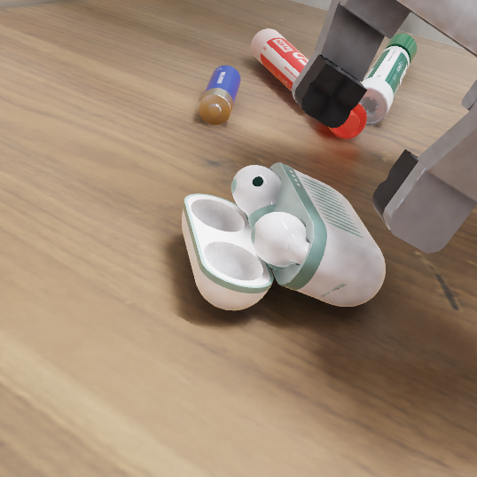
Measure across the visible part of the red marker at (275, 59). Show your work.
True size ≈ 1.7 cm
Edges: (267, 69), (290, 43)
Size in pixels = √((290 - 267)² + (69 - 43)²) = 35 px
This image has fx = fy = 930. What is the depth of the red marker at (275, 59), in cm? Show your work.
Distance from the camera = focal length × true size / size in pixels = 930 × 1.7 / 35 = 45.2 cm
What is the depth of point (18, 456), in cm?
20.0
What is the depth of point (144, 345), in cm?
24.3
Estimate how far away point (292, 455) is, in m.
0.21
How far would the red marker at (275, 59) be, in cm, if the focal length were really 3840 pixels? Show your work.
Distance from the camera = focal length × true size / size in pixels = 3840 × 1.7 / 35 = 186.5 cm
